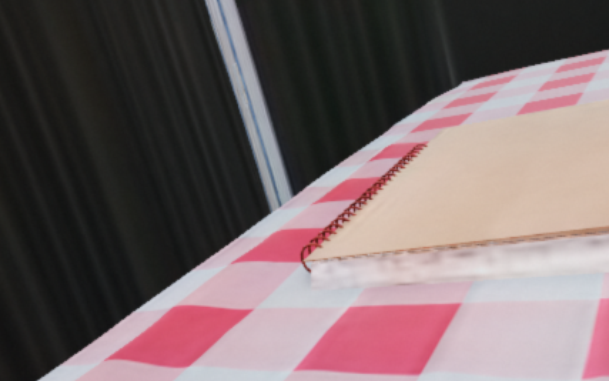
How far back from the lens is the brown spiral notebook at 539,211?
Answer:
About 22.3 cm.
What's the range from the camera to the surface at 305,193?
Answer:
About 40.4 cm.
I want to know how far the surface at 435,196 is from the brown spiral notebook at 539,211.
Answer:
About 6.2 cm.
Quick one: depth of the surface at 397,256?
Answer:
About 22.9 cm.
